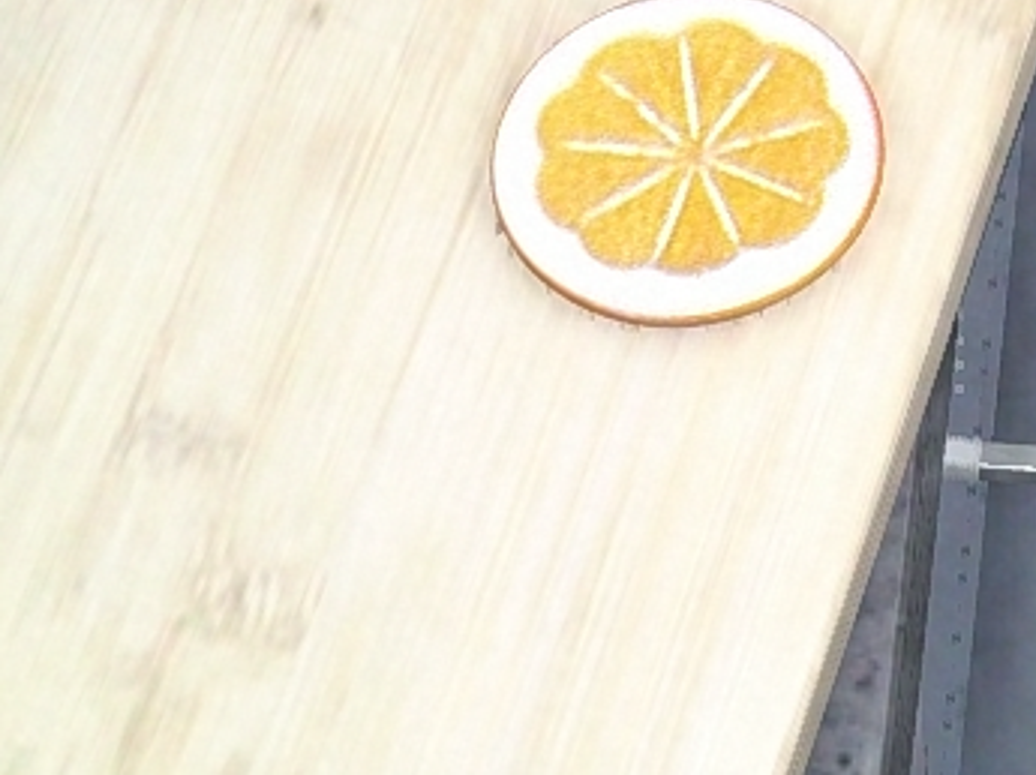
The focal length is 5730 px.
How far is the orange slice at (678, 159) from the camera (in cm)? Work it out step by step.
Actual span ≈ 5.8 cm
Endpoints: (492, 159), (885, 159)
Apparent span = 885 - 492 = 393 px
Depth = focal length · actual span / apparent span = 5730 · 5.8 / 393 = 84.6 cm
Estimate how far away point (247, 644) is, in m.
0.80
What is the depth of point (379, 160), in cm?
84.7
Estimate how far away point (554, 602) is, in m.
0.81
